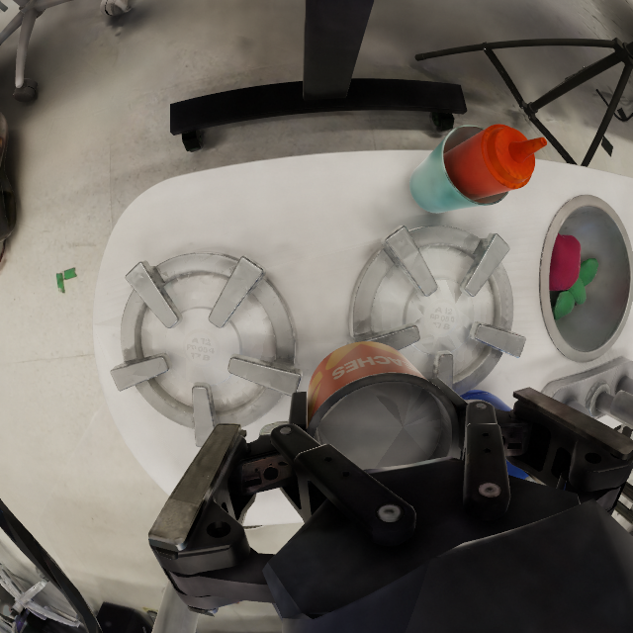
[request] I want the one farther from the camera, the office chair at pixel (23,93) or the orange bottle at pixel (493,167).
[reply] office chair
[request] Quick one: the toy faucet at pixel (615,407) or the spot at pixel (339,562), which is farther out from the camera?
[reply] toy faucet at pixel (615,407)
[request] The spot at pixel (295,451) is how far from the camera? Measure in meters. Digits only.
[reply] 0.10
